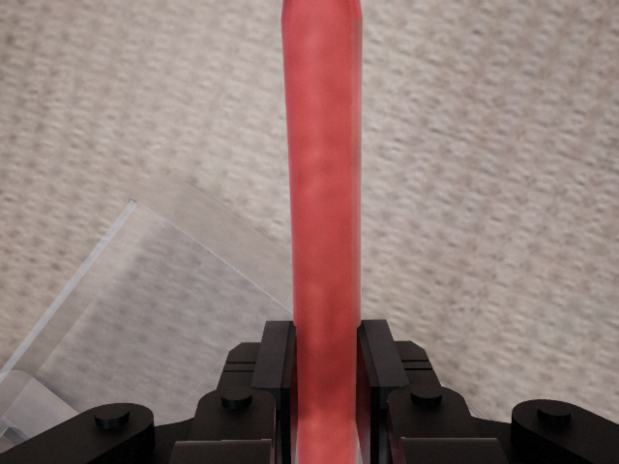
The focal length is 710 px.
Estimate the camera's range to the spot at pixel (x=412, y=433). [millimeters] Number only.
101
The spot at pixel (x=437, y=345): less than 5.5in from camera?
No.
